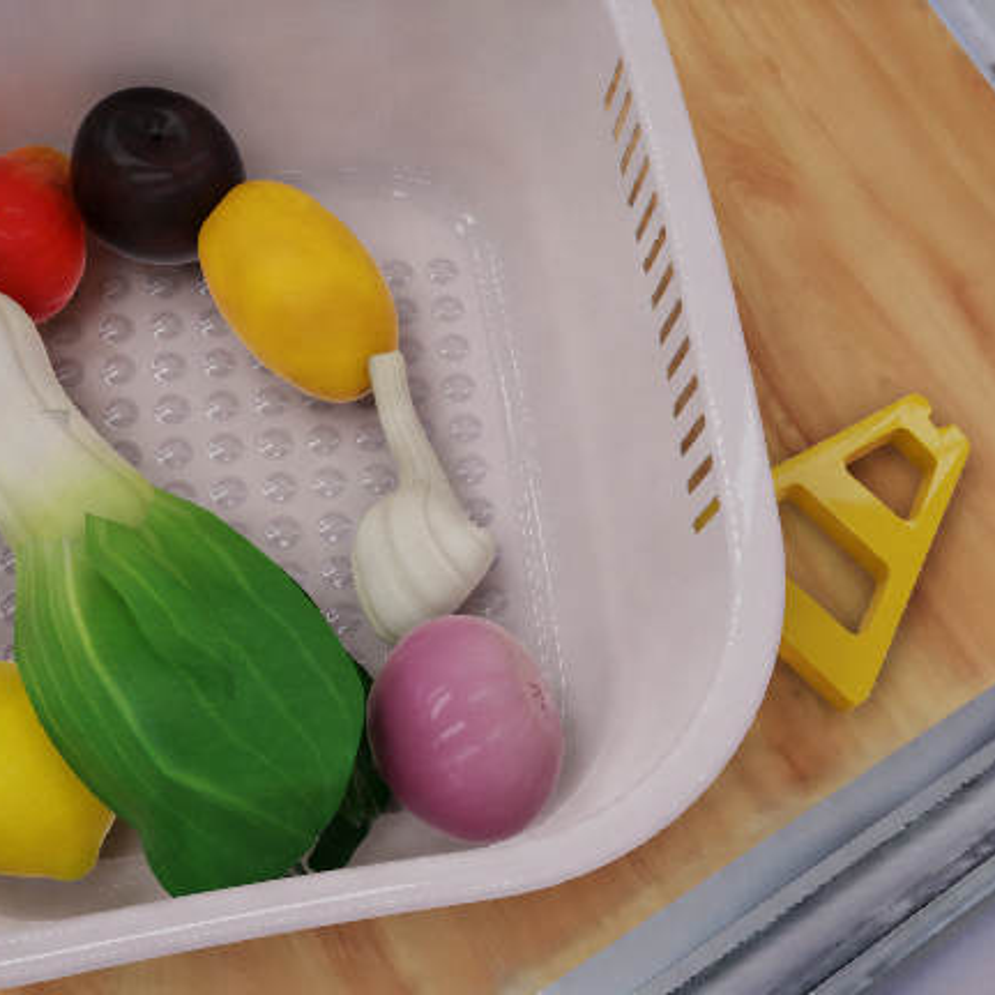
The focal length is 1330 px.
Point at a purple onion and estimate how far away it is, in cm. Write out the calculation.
Pixel: (489, 740)
Edges: (389, 653), (544, 808)
Apparent span = √((544 - 389)² + (808 - 653)²) = 219 px
Physical span ≈ 7.2 cm
Depth = focal length × physical span / apparent span = 1330 × 7.2 / 219 = 43.7 cm
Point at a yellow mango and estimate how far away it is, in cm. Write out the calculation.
Pixel: (263, 272)
Edges: (216, 207), (368, 359)
Apparent span = √((368 - 216)² + (359 - 207)²) = 215 px
Physical span ≈ 8.0 cm
Depth = focal length × physical span / apparent span = 1330 × 8.0 / 215 = 49.5 cm
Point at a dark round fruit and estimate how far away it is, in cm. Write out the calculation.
Pixel: (169, 141)
Edges: (107, 246), (194, 99)
Apparent span = √((194 - 107)² + (246 - 99)²) = 171 px
Physical span ≈ 6.3 cm
Depth = focal length × physical span / apparent span = 1330 × 6.3 / 171 = 49.0 cm
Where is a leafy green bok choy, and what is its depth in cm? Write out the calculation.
Pixel: (229, 740)
Edges: (18, 667), (214, 516)
Apparent span = √((214 - 18)² + (667 - 516)²) = 247 px
Physical span ≈ 7.4 cm
Depth = focal length × physical span / apparent span = 1330 × 7.4 / 247 = 39.8 cm
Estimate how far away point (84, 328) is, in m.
0.509
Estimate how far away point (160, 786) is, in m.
0.370
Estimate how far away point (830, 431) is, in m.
0.568
